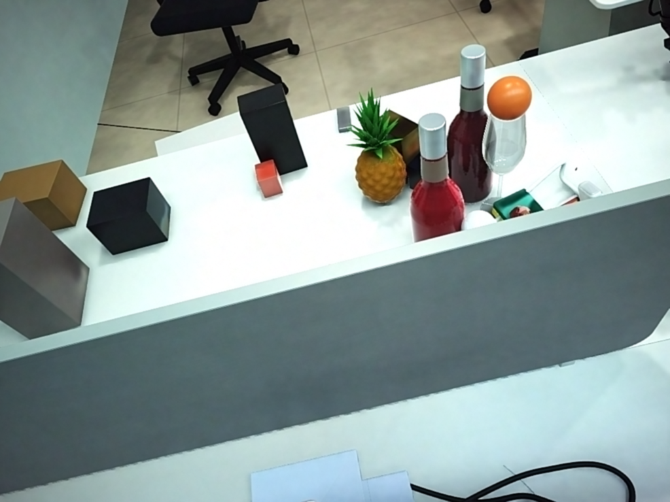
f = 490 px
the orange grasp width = 0.058 m.
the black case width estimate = 0.167 m.
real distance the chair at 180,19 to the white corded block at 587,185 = 2.005 m.
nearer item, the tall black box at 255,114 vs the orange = The orange.
